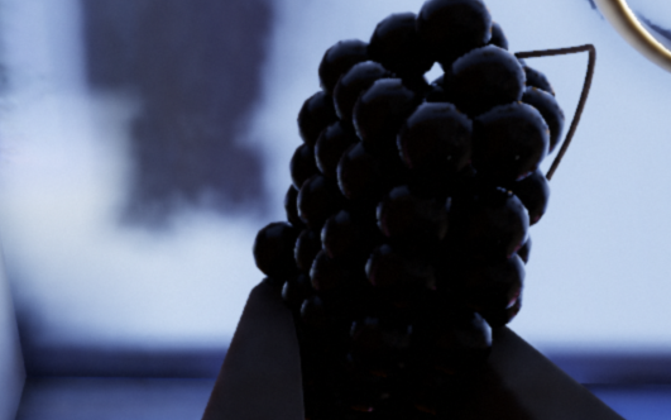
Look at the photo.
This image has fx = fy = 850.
Point 4,25 — depth? (Unit: cm) Just the number. 11.2
For this image, determine the depth of the black bead bracelet at pixel 384,204. (Unit: cm) Just the number. 6.3
Give me the range from the camera to point 268,340. (Unit: cm) Just the number. 7.3
between point 416,292 and point 6,405 which is further from camera point 6,405
What's the depth of point 408,390 in this frame? (Unit: cm) Just the number. 7.4
What's the distance to point 162,137 from the camera position? (Unit: cm) Just the number. 12.5
